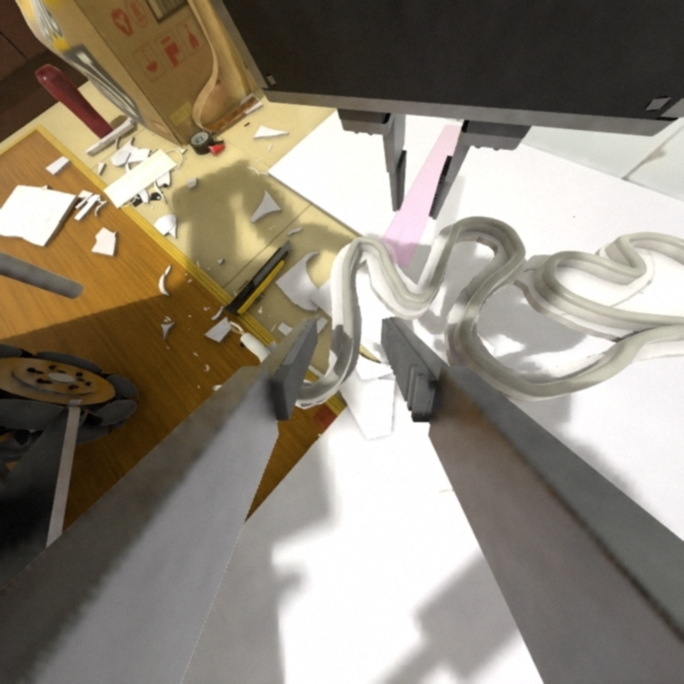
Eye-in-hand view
### Checking: how far is the point at [86, 131] from the white wavy strip @ [587, 289]? In cm, please. Format: JSON
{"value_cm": 119.8}

### How far is the white face mask @ [117, 194] beyond the point at [175, 521] as seen from the camera? In cm, please. Format: JSON
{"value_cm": 47.4}

### Depth-wise, which is further back, the yellow utility knife @ [266, 273] or the white wavy strip @ [587, 289]? Format: JSON
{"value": "yellow utility knife"}

### Find the depth of the point at [86, 131]. In cm, please. Format: JSON
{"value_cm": 60.9}

### 20 centimetres: is the point at [223, 120] farther than that from the camera? Format: JSON
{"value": true}

### Which object, the point at [444, 95] or the point at [172, 139], has more distance to the camera? Format: JSON
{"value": "point at [172, 139]"}

